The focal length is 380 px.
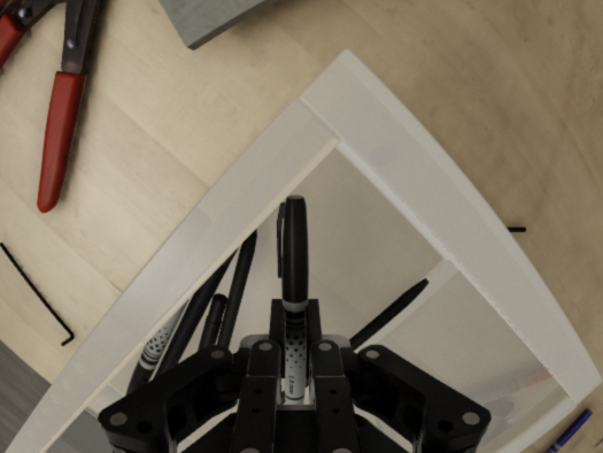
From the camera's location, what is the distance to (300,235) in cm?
16.6

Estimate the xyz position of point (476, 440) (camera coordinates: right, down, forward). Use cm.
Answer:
(5.7, 7.0, 10.0)

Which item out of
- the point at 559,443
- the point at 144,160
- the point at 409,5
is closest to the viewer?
the point at 409,5

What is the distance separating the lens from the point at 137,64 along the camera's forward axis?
175 millimetres

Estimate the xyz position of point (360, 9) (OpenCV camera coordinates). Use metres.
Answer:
(0.030, -0.110, 0.169)

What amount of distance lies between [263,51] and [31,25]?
0.471ft

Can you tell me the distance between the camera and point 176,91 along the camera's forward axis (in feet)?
0.59

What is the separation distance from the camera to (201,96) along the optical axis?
0.18 meters

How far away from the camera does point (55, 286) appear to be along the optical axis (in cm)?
21.8

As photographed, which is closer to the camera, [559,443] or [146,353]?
[146,353]

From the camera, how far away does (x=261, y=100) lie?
0.604 feet

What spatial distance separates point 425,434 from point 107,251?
0.20 metres

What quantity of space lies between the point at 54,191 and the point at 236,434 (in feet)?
0.56

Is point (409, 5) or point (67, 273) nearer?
point (409, 5)

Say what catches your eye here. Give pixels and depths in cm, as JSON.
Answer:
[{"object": "thin black pen", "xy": [362, 334], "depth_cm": 22.2}]

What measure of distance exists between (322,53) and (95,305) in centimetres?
20.9

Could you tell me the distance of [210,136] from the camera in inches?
7.46

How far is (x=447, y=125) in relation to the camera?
0.19 metres
